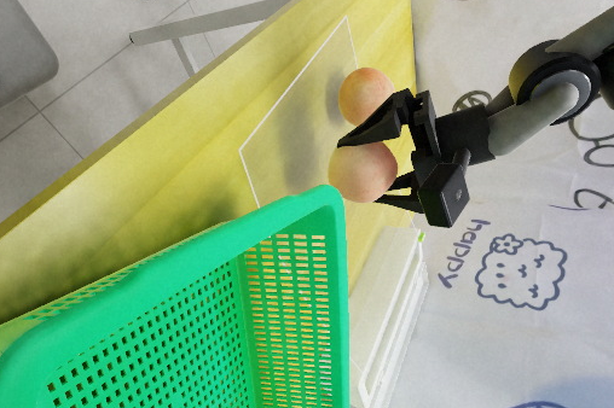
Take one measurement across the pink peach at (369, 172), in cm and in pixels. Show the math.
Actual size ≈ 7.6 cm
Opposite edges: (327, 177), (397, 169)
Size in pixels = √((397 − 327)² + (177 − 169)²) = 70 px
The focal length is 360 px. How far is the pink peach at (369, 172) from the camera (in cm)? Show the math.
Distance from the camera = focal length × actual size ÷ size in pixels = 360 × 7.6 ÷ 70 = 39.1 cm
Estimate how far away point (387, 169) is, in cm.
38.6
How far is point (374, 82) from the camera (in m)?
0.458
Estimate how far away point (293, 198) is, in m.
0.256
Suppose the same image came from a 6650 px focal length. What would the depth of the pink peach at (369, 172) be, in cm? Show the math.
Distance from the camera = focal length × actual size ÷ size in pixels = 6650 × 7.6 ÷ 70 = 722.0 cm
